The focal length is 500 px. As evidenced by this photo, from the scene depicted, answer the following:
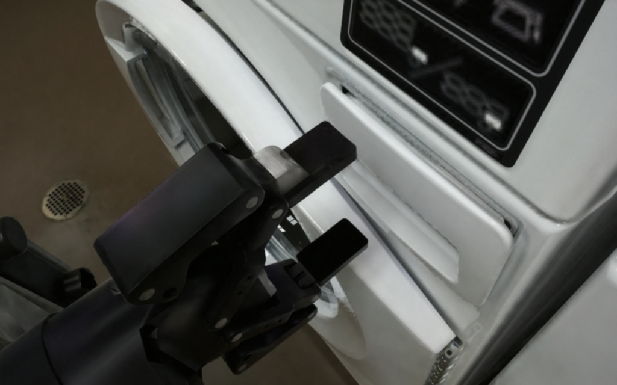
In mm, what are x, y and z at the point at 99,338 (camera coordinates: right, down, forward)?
(-80, 56, 189)

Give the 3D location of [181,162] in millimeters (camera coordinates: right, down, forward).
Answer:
(-207, -50, 808)

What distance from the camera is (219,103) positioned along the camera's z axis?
15.13 inches

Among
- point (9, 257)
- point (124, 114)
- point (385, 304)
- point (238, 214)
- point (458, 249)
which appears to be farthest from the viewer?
point (124, 114)

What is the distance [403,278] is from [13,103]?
1.606 meters

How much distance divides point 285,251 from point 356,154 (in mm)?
570

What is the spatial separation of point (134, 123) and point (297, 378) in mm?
885

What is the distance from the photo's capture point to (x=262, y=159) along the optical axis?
190 millimetres

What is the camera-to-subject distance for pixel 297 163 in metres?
0.201

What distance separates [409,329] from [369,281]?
44 mm

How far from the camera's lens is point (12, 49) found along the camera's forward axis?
5.630 feet

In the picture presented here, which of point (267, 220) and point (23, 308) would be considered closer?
point (267, 220)

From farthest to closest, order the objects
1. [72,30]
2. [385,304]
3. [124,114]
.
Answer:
[72,30] → [124,114] → [385,304]

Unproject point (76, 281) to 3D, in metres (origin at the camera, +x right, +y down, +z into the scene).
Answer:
(-0.127, 0.049, 0.271)

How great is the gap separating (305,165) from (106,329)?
0.328ft

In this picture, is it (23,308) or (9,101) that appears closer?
(23,308)

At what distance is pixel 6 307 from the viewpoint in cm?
21.8

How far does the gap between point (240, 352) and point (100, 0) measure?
41.7cm

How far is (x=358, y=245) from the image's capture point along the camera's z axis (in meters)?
0.279

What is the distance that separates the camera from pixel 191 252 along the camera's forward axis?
0.554ft

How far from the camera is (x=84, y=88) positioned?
5.156ft

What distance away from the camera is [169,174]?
4.434ft

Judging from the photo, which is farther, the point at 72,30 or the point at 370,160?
the point at 72,30
